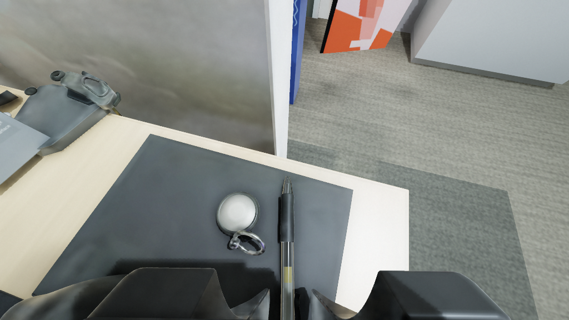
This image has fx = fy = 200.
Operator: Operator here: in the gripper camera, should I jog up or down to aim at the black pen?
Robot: Up.
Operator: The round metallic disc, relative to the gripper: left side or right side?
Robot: Left.
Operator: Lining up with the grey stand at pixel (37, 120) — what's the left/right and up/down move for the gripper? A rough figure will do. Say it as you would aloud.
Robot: Left: twenty-eight centimetres / up: eleven centimetres.
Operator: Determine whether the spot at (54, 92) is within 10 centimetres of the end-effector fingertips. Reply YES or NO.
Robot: NO.
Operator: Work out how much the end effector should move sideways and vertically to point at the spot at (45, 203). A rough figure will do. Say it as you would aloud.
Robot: Left: twenty-three centimetres / up: three centimetres.
